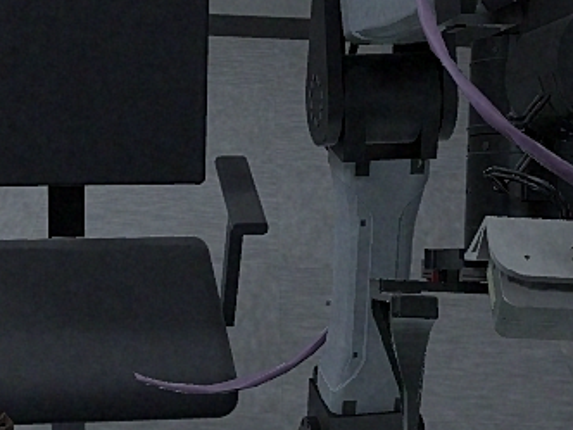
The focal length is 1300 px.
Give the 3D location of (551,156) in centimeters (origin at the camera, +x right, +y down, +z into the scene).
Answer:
(10.4, -2.3, 51.6)

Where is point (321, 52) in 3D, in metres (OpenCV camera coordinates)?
(0.024, -0.108, 0.863)

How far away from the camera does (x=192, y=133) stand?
2020 millimetres

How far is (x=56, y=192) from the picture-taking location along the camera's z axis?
2108mm

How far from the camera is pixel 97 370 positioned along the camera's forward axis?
5.663 ft

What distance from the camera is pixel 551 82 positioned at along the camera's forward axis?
55.8 centimetres

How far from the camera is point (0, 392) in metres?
1.682

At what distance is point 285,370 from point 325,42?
261 millimetres

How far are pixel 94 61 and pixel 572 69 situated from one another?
4.841 feet

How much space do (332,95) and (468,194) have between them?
228 millimetres

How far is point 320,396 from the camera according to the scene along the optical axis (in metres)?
0.969

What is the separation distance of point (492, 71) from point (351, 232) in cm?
28.7

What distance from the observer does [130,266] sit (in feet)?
6.527

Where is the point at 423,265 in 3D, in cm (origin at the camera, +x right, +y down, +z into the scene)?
(7.1, 2.6, 68.1)

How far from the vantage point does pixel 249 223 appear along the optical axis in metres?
1.768

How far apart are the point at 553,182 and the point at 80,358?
1222 millimetres

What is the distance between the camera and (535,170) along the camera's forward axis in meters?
0.621
